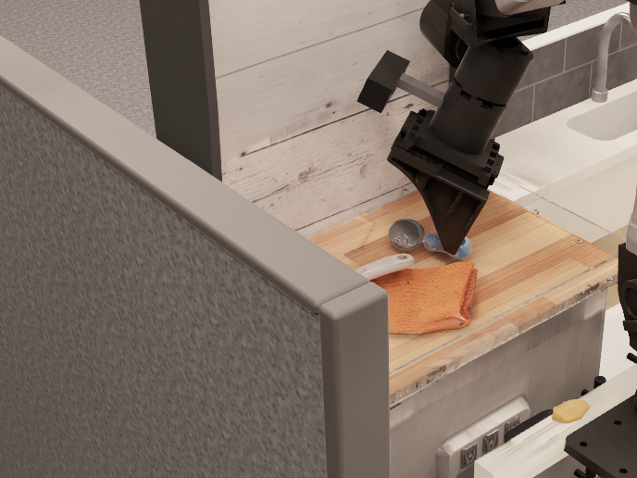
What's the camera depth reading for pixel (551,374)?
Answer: about 123.2 cm
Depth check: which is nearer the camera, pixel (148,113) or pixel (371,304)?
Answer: pixel (371,304)
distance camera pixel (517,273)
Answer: about 119.9 cm
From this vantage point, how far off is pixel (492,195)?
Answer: about 133.1 cm
